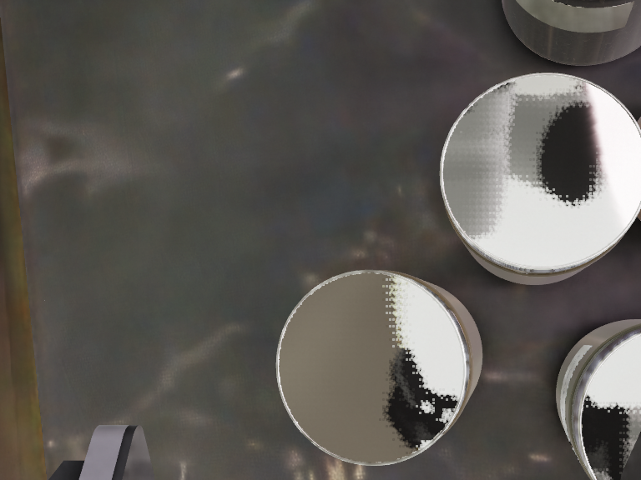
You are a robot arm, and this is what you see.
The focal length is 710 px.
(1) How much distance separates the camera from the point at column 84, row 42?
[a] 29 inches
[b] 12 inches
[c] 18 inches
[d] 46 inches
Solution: [c] 18 inches
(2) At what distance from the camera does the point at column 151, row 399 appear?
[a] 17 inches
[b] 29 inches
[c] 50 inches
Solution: [a] 17 inches
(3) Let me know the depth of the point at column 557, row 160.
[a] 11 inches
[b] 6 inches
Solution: [a] 11 inches
